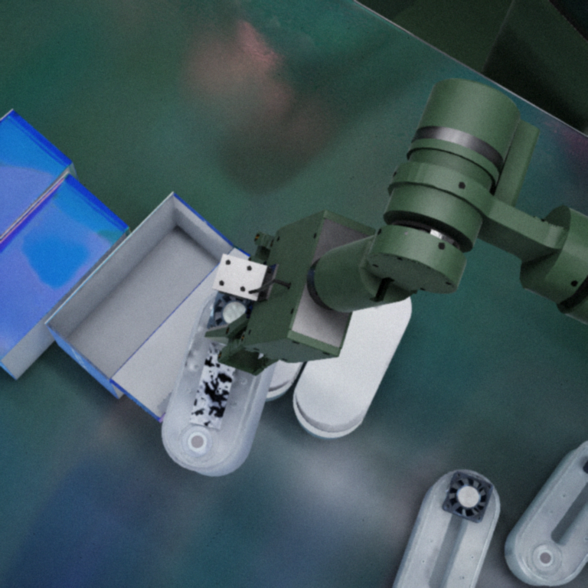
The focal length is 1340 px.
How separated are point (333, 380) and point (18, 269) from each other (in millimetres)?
315

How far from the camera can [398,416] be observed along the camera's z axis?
1.35m

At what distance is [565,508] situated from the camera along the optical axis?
1.27 m

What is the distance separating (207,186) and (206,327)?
12.31 inches

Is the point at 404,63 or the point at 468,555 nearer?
the point at 468,555

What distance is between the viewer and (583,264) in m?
0.78

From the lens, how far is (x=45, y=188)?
128.4 cm

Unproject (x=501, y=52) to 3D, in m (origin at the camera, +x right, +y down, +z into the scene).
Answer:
(0.231, -0.269, 1.493)

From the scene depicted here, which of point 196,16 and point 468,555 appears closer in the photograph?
point 468,555

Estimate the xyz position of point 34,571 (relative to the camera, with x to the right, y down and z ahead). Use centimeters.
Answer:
(-25.0, 26.8, 129.6)

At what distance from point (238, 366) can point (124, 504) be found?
35.1 centimetres

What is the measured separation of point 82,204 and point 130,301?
12.8 cm

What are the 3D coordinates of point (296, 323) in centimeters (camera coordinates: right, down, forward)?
(0.2, 1.9, 88.6)

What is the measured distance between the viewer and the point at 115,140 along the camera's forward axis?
1406mm

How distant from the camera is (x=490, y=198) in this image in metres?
0.77

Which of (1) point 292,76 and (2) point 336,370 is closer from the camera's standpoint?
(2) point 336,370

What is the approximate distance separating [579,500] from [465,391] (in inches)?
6.07

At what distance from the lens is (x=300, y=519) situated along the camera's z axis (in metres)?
1.32

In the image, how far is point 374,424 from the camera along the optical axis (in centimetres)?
134.5

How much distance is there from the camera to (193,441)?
43.11 inches

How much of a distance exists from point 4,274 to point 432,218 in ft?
2.01
